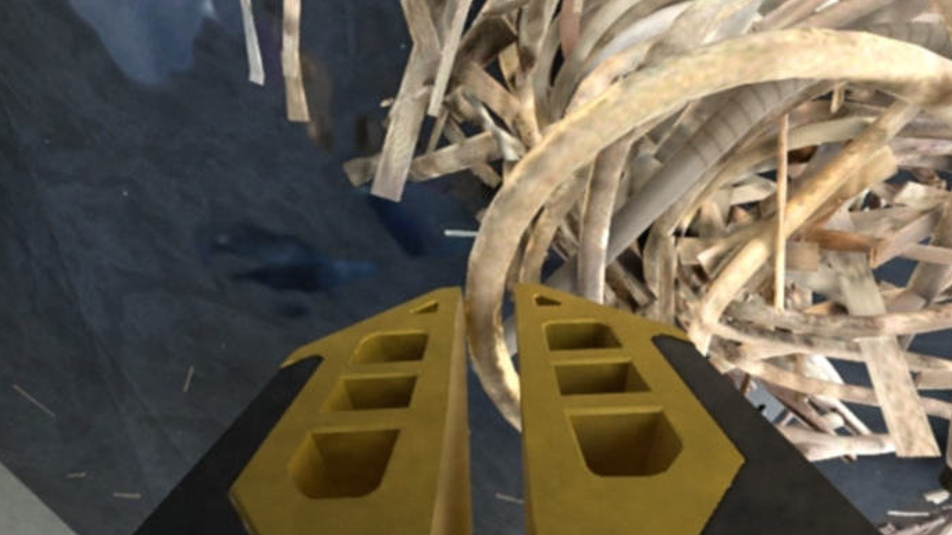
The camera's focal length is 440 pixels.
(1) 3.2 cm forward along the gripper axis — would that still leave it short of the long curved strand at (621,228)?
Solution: Yes
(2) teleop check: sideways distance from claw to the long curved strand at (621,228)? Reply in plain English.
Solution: Looks like 4.3 cm to the right.
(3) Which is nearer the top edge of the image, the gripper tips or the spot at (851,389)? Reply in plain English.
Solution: The gripper tips are nearer the top of the image than the spot at (851,389).
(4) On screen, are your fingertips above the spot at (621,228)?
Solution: No.
